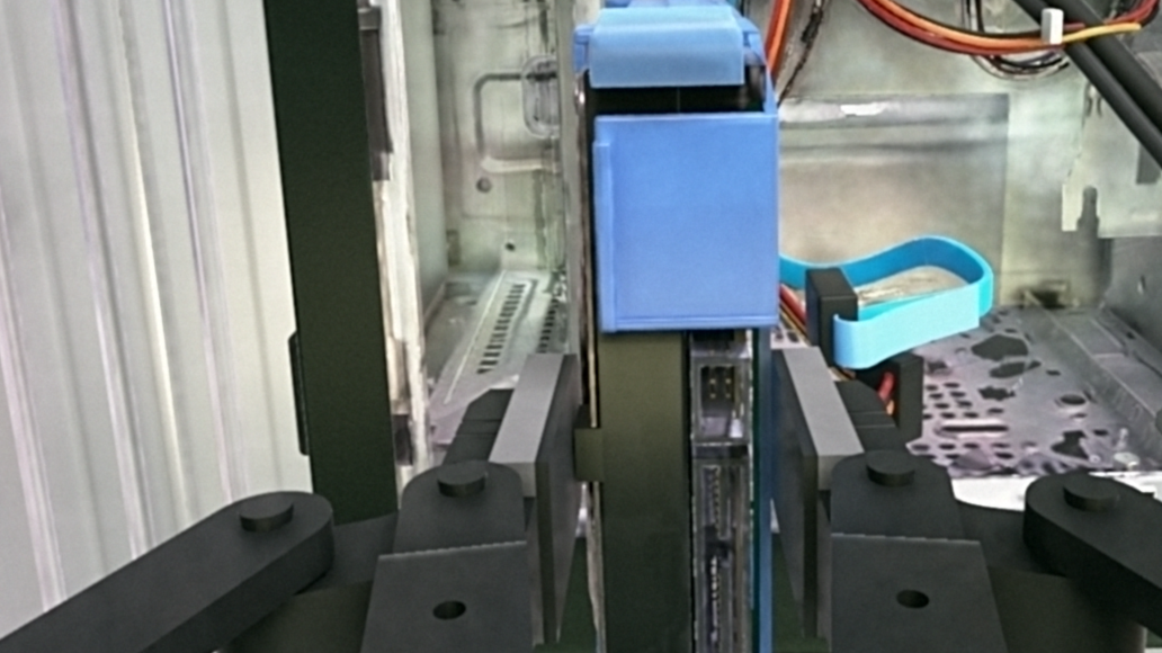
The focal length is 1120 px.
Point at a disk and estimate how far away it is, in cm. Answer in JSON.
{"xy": [681, 146], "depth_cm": 13.4}
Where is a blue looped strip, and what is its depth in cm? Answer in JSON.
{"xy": [825, 328], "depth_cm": 23.1}
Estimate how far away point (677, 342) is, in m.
0.143
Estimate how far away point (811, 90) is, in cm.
40.7
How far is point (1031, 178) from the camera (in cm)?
41.5
